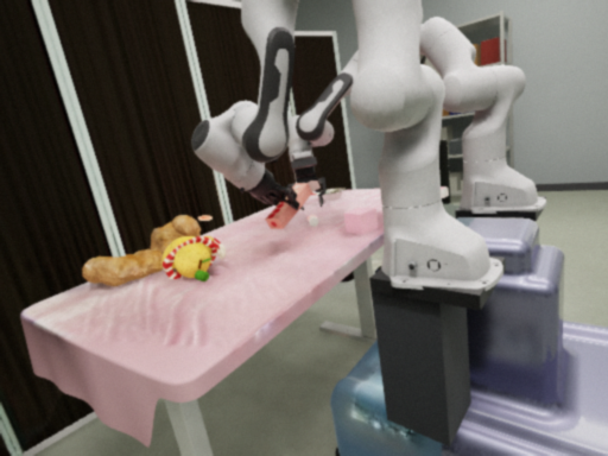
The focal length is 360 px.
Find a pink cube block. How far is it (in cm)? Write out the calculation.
Position in the image: (360, 219)
Edge pixels: (344, 221), (377, 221)
Size in the image = 377 - 344 = 33 px
True size ≈ 10.0 cm
Distance from the camera = focal length × true size / size in the image = 360 × 10.0 / 33 = 109.1 cm
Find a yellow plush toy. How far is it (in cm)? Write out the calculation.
Position in the image: (182, 255)
Edge pixels: (162, 258), (214, 258)
Size in the image = 214 - 162 = 52 px
True size ≈ 13.5 cm
Distance from the camera = focal length × true size / size in the image = 360 × 13.5 / 52 = 93.5 cm
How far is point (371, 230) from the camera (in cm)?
109.5
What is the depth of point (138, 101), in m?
1.590
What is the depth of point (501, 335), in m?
0.802
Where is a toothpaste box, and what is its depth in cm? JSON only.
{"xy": [285, 214], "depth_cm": 98.3}
